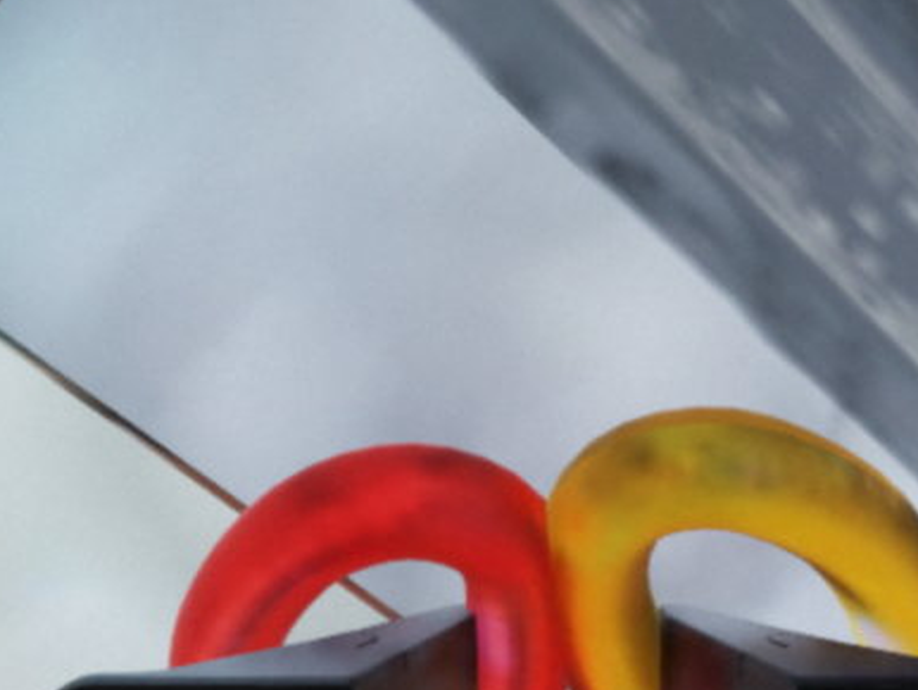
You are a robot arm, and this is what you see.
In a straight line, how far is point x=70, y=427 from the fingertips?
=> approx. 8.1cm
